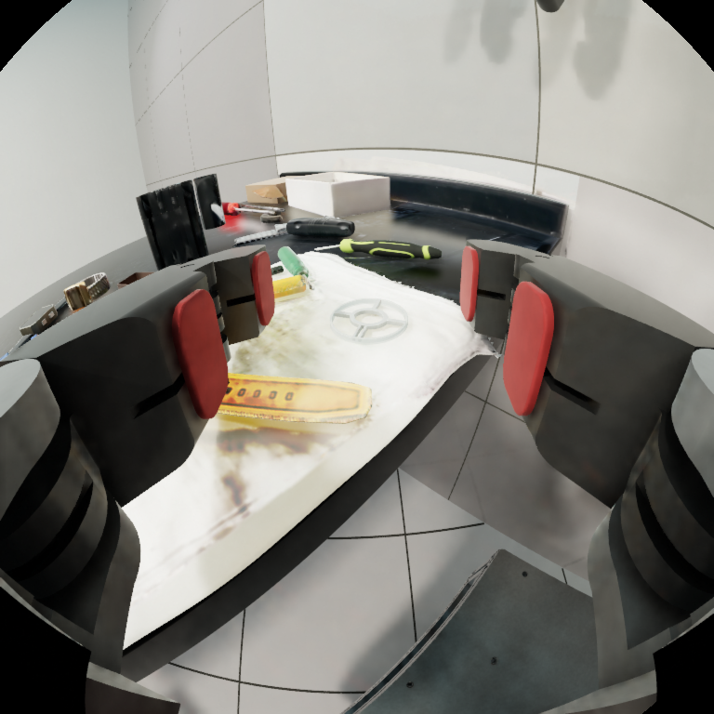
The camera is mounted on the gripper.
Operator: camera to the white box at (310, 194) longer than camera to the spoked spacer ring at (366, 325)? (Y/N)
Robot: Y
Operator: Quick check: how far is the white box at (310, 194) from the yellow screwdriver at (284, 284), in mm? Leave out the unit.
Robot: 278
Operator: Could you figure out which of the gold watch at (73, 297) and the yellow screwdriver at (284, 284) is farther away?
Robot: gold watch
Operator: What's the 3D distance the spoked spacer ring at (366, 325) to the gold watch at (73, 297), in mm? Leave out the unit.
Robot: 322
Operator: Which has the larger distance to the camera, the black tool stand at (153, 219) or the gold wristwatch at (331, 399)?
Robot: black tool stand
